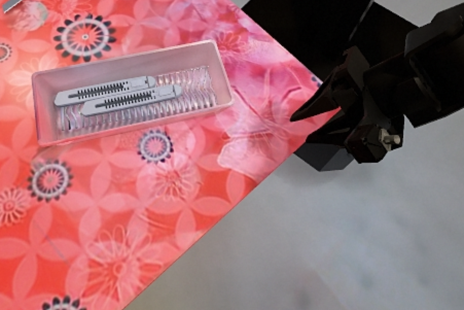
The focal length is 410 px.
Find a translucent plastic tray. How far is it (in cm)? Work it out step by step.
Location: (147, 64)
Opposite edges: (35, 111), (227, 75)
Apparent size = sqrt((227 - 35)^2 + (111 - 75)^2) = 195 px
Real size ≈ 28.3 cm
Distance from the camera = focal length * real size / apparent size = 410 * 28.3 / 195 = 59.5 cm
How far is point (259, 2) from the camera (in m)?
1.476
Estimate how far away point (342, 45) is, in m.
1.296
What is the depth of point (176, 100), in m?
0.646
